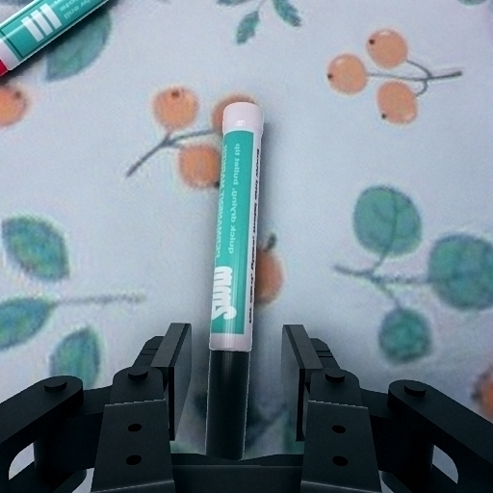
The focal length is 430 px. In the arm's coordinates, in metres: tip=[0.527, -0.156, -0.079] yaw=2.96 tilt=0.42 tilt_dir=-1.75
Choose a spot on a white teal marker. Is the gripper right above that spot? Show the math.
White teal marker: at (234, 230)
Spot straight below the gripper: (236, 356)
Gap right in the picture ≈ -0.002 m
Gap up in the picture ≈ 0.047 m
Picture right, in the arm's axes = (cos(yaw), sin(yaw)) = (cos(2.96), sin(2.96)) = (-0.984, 0.181)
Picture up, in the arm's axes = (-sin(yaw), cos(yaw)) = (-0.181, -0.984)
Move = gap right * picture right + gap up * picture up = -0.002 * (-0.984, 0.181) + 0.047 * (-0.181, -0.984) = (-0.007, -0.047) m
Target = tip + move = (0.527, -0.156) + (-0.007, -0.047) = (0.520, -0.203) m
Length of the move = sqrt((-0.007)^2 + (-0.047)^2) = 0.048 m
Lined up (within 0.02 m)? 0.048 >= 0.02, so no
